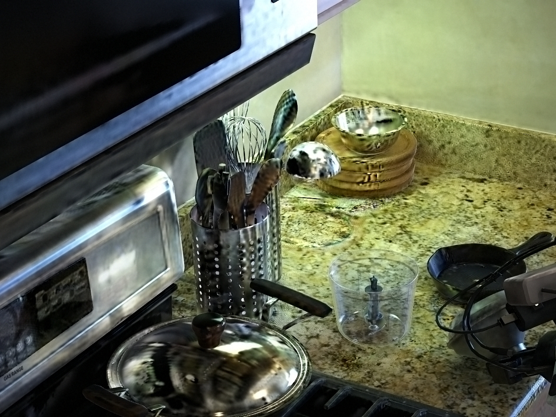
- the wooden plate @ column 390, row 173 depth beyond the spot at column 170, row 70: 3.3 ft.
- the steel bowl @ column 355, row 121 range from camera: 8.3 ft.
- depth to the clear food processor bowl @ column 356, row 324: 6.6 ft.
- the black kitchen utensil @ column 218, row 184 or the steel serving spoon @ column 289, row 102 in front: The black kitchen utensil.
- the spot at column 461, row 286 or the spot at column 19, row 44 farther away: The spot at column 461, row 286.
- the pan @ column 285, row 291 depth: 6.4 ft.
